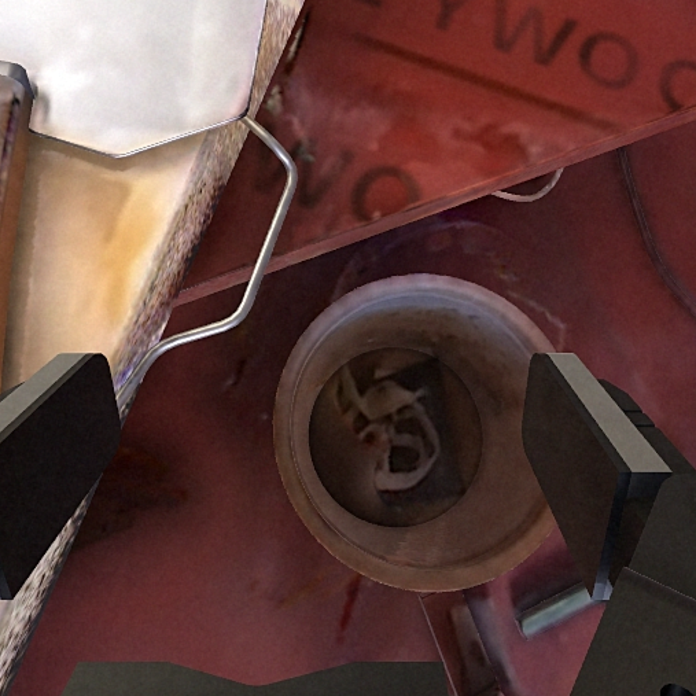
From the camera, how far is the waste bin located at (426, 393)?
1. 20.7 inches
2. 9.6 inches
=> 1
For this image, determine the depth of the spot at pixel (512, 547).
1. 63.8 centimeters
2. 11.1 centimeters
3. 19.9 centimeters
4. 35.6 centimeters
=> 4
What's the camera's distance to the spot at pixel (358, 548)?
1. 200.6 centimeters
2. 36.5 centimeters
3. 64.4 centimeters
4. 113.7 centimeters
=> 2
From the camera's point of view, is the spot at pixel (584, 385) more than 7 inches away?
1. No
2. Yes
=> 1
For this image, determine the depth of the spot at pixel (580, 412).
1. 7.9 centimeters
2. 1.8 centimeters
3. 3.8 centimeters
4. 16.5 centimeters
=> 1
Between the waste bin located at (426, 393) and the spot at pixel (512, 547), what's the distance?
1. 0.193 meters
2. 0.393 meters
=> 1
